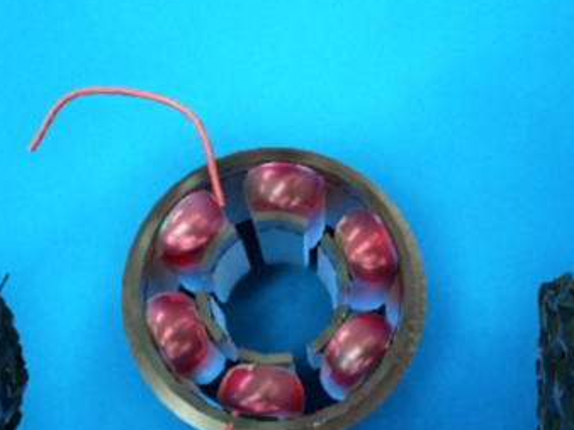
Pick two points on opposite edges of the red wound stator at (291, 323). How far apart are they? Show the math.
Physical span ~ 3.5 cm
Opposite edges: (139, 370), (426, 283)
Span in pixels = sqrt((426 - 139)**2 + (370 - 283)**2) = 300 px
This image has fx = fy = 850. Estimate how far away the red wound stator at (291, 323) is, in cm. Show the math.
Depth = focal length * physical span / span in pixels = 850 * 3.5 / 300 = 9.9 cm
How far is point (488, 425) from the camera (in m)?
0.117
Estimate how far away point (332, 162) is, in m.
0.103
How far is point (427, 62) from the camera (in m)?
0.129
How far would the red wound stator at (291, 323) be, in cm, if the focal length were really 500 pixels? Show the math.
Depth = focal length * physical span / span in pixels = 500 * 3.5 / 300 = 5.8 cm
